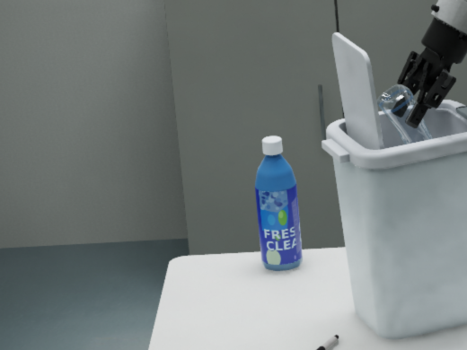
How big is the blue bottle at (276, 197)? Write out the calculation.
True size ≈ 20.7 cm
Endpoints: (273, 155), (282, 270)
Size in pixels = √((282 − 273)² + (270 − 155)²) = 115 px
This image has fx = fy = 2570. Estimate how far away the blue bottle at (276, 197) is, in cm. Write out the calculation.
Distance from the camera = focal length × true size / size in pixels = 2570 × 20.7 / 115 = 462.6 cm
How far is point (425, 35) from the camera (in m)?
4.117
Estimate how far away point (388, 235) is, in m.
4.104
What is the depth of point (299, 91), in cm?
603.1
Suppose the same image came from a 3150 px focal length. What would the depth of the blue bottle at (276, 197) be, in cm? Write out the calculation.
Distance from the camera = focal length × true size / size in pixels = 3150 × 20.7 / 115 = 567.0 cm
